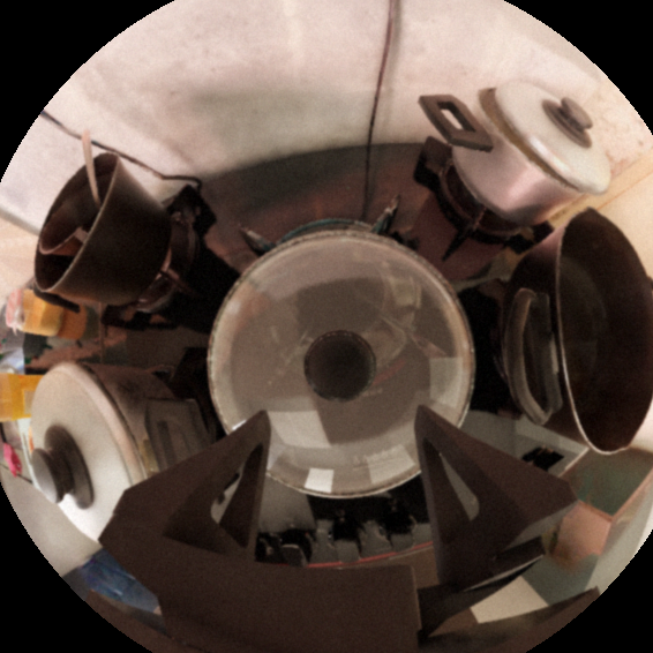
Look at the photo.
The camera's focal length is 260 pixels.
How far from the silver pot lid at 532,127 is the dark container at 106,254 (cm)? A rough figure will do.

40 cm

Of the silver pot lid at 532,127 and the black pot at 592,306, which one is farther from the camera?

the black pot

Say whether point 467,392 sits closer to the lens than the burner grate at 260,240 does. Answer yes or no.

yes

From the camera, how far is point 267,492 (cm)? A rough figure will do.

26 cm

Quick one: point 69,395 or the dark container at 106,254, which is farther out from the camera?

the dark container at 106,254

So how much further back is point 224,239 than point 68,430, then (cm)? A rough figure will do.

20 cm

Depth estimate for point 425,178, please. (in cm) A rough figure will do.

31 cm

